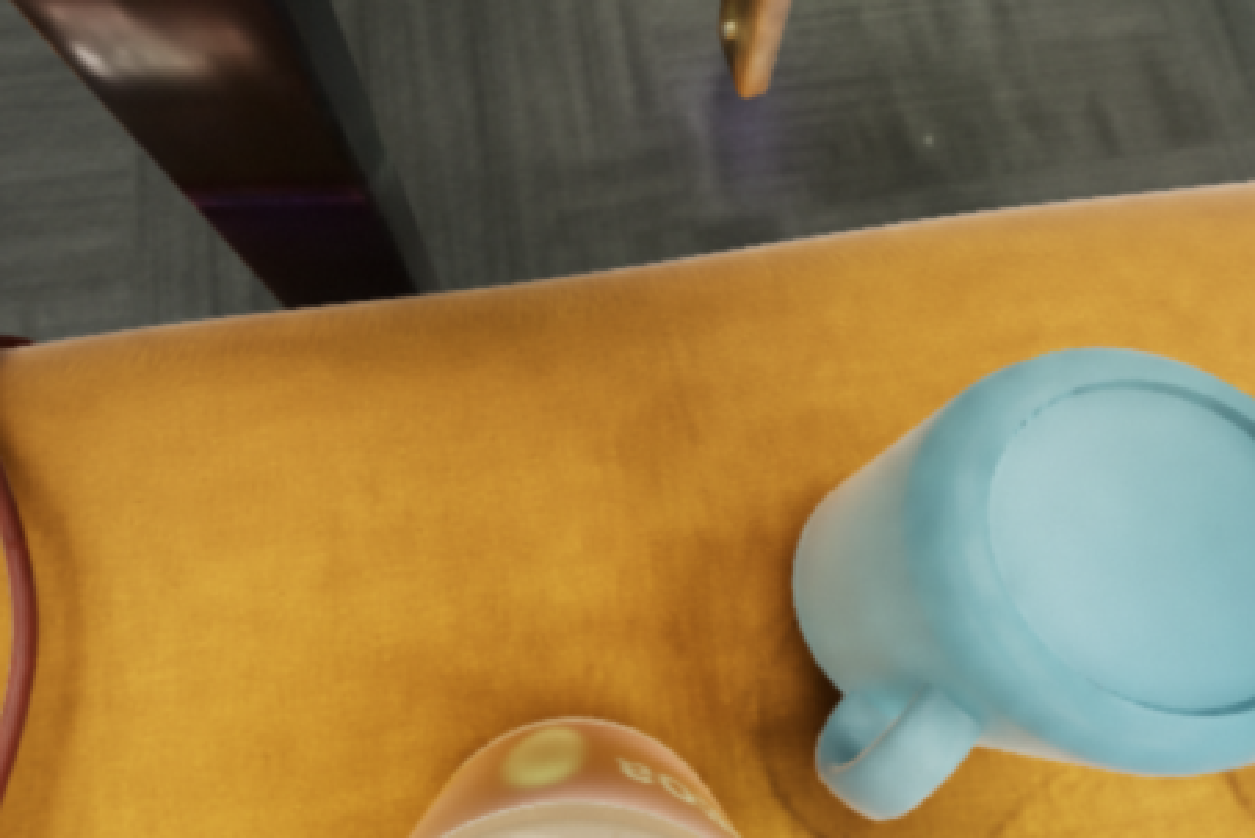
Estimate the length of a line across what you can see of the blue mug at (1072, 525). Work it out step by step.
Actual span: about 7.7 cm
Opposite edges: (1048, 354), (1107, 771)
Apparent span = sqrt((1107 - 1048)^2 + (771 - 354)^2) = 421 px
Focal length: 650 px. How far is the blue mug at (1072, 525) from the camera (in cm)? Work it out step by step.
Distance = focal length * actual span / apparent span = 650 * 7.7 / 421 = 11.9 cm
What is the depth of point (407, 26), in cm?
77.1
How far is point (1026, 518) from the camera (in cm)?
12.0
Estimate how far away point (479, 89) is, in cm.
75.6
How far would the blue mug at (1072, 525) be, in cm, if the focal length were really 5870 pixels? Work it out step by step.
Distance = focal length * actual span / apparent span = 5870 * 7.7 / 421 = 107.4 cm
